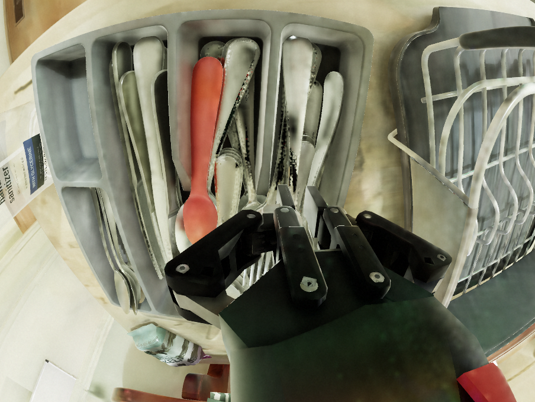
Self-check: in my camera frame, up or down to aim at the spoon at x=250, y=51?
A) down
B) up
B
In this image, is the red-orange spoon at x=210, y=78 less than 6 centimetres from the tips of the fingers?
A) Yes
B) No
B
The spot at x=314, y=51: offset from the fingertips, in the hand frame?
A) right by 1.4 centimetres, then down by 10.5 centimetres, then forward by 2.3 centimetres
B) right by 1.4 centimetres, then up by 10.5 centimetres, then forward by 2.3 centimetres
B
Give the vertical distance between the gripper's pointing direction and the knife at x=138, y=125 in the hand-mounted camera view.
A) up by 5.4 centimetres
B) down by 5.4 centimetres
A
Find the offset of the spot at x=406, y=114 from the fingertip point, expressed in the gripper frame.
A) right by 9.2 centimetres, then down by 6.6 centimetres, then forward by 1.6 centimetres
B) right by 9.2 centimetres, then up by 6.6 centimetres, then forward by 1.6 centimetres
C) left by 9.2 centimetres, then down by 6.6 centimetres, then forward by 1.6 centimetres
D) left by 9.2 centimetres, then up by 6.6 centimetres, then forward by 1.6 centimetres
B
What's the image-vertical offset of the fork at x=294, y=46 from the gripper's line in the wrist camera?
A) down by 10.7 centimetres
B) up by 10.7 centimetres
B
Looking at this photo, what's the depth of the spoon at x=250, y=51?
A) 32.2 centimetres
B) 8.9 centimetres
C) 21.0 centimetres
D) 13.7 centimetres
D
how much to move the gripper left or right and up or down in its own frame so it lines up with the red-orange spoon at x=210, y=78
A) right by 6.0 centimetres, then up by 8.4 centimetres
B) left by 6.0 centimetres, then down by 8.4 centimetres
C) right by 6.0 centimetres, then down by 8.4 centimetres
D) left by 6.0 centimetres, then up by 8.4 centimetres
D
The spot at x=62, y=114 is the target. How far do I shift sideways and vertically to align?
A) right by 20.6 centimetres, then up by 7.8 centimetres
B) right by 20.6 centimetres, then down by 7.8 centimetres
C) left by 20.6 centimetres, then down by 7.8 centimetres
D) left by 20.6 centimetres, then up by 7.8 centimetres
D
